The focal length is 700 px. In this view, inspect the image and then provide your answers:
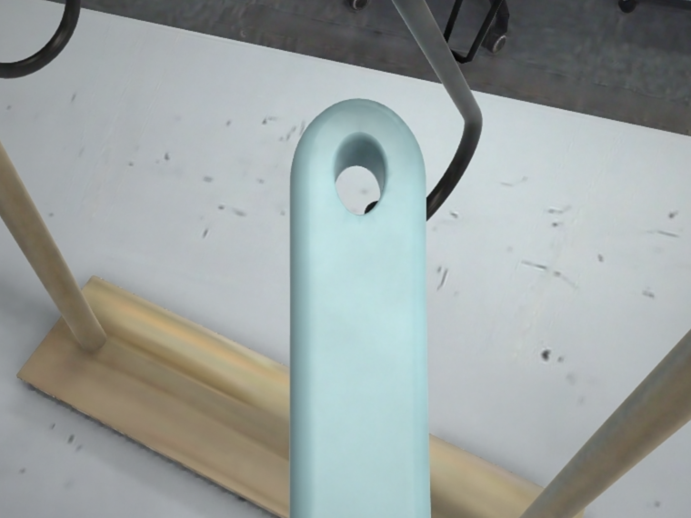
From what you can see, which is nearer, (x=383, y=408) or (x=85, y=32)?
(x=383, y=408)

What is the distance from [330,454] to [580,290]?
416 millimetres

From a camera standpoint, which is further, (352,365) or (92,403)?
(92,403)

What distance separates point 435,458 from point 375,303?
12.47 inches

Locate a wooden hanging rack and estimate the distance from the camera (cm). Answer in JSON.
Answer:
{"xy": [213, 391], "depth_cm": 42.1}

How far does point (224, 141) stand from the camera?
1.800 feet

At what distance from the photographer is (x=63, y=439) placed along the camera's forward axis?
42.3 cm

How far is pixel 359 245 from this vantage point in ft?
0.356

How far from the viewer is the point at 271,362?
430 millimetres

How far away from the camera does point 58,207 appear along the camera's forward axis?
51.4 centimetres

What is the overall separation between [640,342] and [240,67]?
1.246 ft

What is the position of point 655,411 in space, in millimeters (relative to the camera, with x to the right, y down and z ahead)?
(83, 41, 188)

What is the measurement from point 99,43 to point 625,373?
1.631 ft

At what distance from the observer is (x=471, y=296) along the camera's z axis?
477mm

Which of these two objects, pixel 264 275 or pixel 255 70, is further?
pixel 255 70

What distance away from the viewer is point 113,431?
42.6 centimetres

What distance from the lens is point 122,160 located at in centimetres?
53.8

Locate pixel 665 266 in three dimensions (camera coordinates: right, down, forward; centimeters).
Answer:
(22.5, 0.5, 49.1)

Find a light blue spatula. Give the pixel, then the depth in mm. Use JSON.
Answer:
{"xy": [379, 386], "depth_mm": 102}
